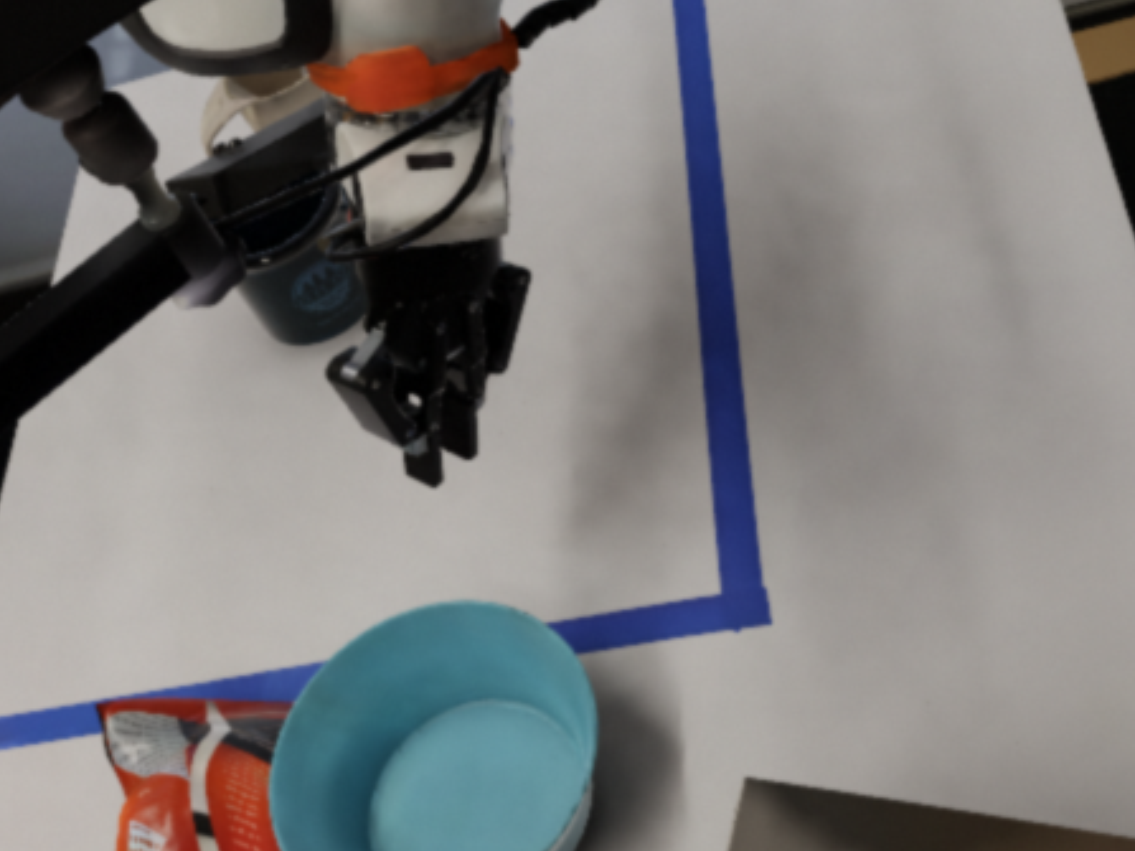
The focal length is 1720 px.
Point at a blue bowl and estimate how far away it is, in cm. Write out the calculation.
Pixel: (384, 811)
Endpoints: (271, 760), (594, 760)
Apparent size = 594 − 271 = 323 px
True size ≈ 17.0 cm
Depth = focal length × true size / apparent size = 1720 × 17.0 / 323 = 90.5 cm
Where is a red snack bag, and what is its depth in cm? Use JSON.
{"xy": [189, 819], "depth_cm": 87.3}
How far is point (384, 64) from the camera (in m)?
0.750
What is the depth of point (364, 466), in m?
1.091
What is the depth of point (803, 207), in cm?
110.2
